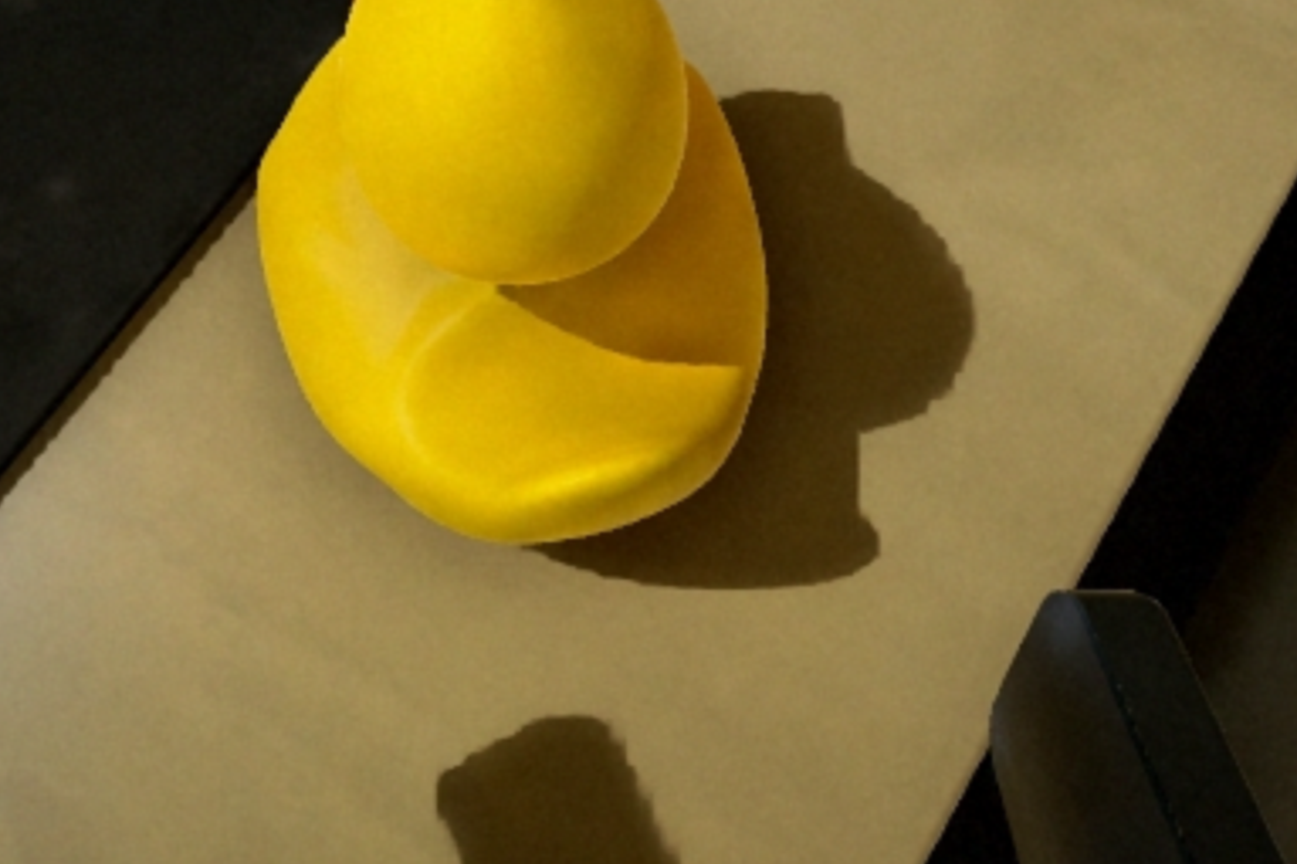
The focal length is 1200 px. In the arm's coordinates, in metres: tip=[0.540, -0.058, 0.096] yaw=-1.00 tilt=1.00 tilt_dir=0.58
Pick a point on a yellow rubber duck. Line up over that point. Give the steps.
Yellow rubber duck: at (414, 245)
Spot straight below the gripper: (487, 571)
Offset right in the picture ≈ -0.005 m
Offset up in the picture ≈ 0.028 m
Picture right, in the arm's axes = (cos(yaw), sin(yaw)) = (cos(-1.00), sin(-1.00)) = (0.540, -0.841)
Picture up, in the arm's axes = (-sin(yaw), cos(yaw)) = (0.841, 0.540)
Move = offset right × picture right + offset up × picture up = -0.005 × (0.540, -0.841) + 0.028 × (0.841, 0.540) = (0.021, 0.019) m
Target = tip + move = (0.540, -0.058) + (0.021, 0.019) = (0.561, -0.039) m
Distance to move = √(0.021² + 0.019²) = 0.028 m
Lined up already (within 0.02 m)? 0.028 ≥ 0.02, so no
